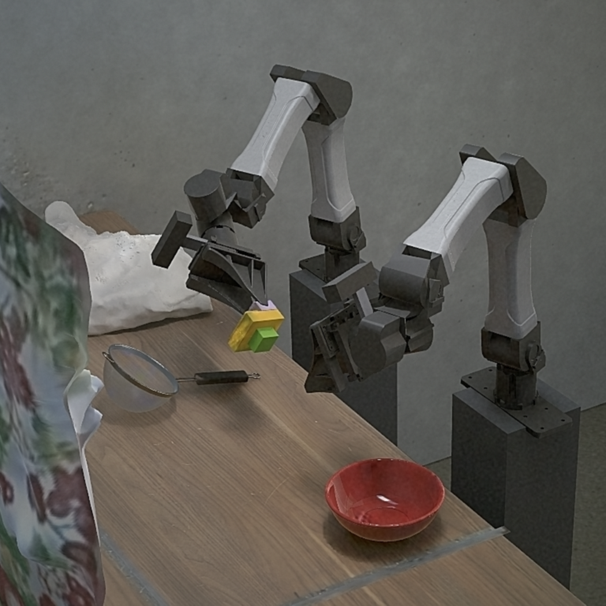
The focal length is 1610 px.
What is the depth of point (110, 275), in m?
2.756
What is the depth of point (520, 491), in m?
2.477
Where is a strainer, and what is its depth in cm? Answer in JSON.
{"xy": [150, 380], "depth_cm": 254.6}
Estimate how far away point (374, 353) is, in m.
2.093
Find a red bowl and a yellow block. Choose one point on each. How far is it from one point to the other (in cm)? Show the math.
Red bowl: pixel (398, 495), depth: about 225.7 cm
Yellow block: pixel (259, 332), depth: about 235.5 cm
Gap across the image: about 29.8 cm
Depth gap = 235.5 - 225.7 = 9.8 cm
Straight-line distance = sqrt(gap across the image^2 + depth gap^2) = sqrt(29.8^2 + 9.8^2) = 31.4 cm
